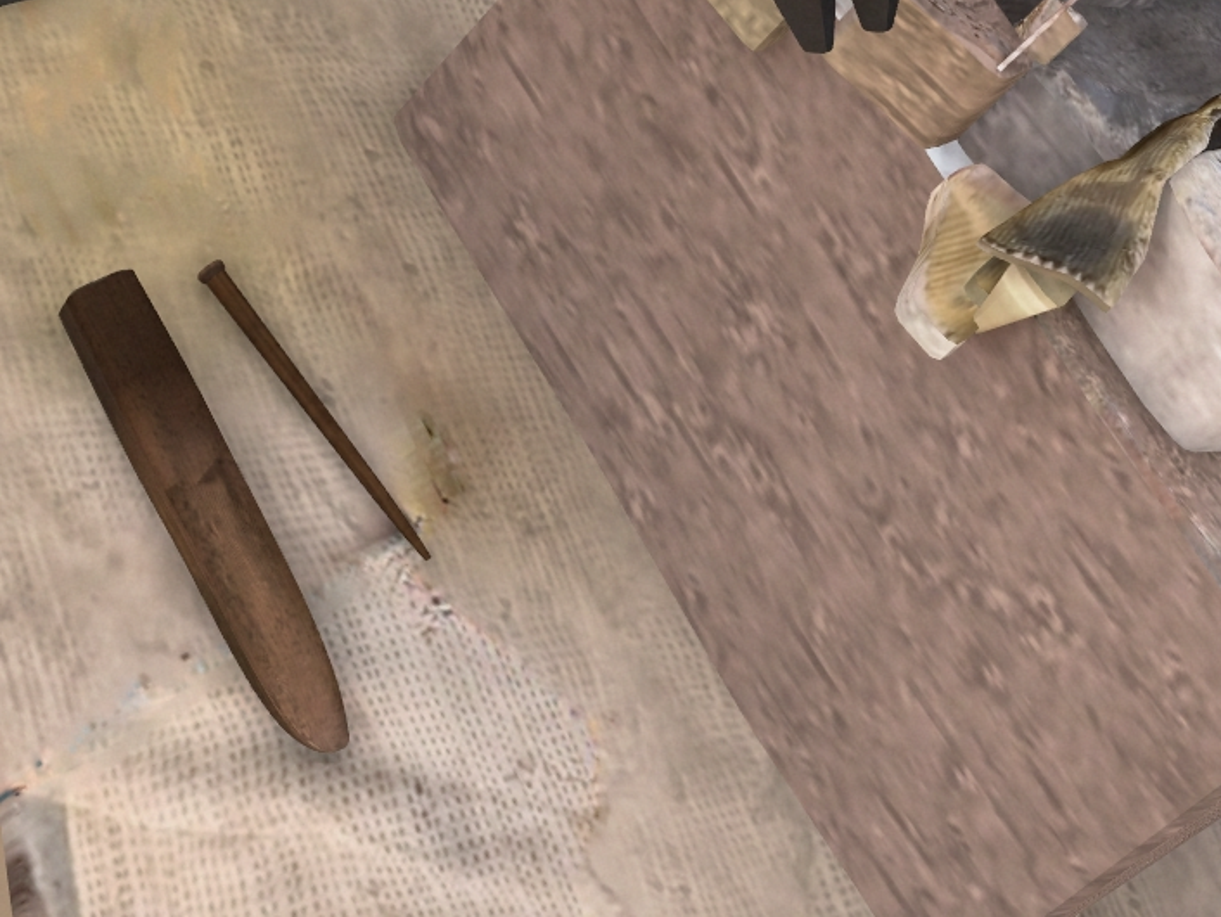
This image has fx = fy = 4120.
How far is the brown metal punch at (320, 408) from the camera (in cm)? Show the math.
True span ≈ 13.2 cm
Edge pixels: (207, 266), (399, 507)
Span in the image = √((399 - 207)² + (507 - 266)²) = 308 px
Depth = focal length · true span / span in the image = 4120 · 13.2 / 308 = 176.6 cm
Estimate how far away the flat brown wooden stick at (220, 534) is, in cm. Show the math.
True span ≈ 21.6 cm
Edge pixels: (91, 282), (331, 752)
Span in the image = √((331 - 91)² + (752 - 282)²) = 528 px
Depth = focal length · true span / span in the image = 4120 · 21.6 / 528 = 168.5 cm
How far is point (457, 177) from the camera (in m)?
1.858
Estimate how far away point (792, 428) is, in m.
1.751
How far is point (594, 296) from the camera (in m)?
1.816
